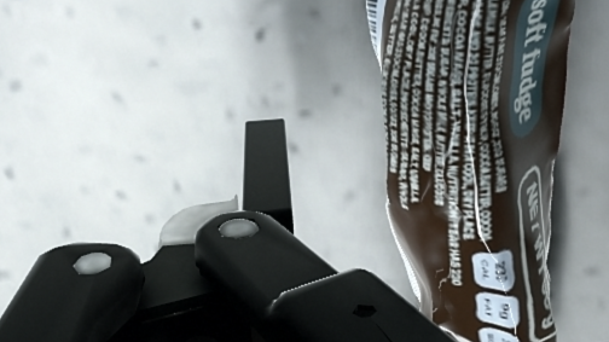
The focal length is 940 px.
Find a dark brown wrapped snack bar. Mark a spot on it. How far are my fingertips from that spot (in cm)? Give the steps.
Where the fingertips would meet: pixel (455, 145), depth ≈ 17.4 cm
Dark brown wrapped snack bar: pixel (482, 90), depth ≈ 15.9 cm
Ahead = object depth - fingertip depth = 15.9 - 17.4 = -1.5 cm
Right of the fingertips ≈ 0.2 cm
Down from the fingertips ≈ -1.0 cm
Total distance = sqrt(ahead^2 + right^2 + down^2) = sqrt((-1.5)^2 + 0.2^2 + (-1.0)^2) = 1.8 cm
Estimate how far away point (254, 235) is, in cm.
12.1
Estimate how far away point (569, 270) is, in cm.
21.1
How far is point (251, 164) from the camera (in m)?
0.146
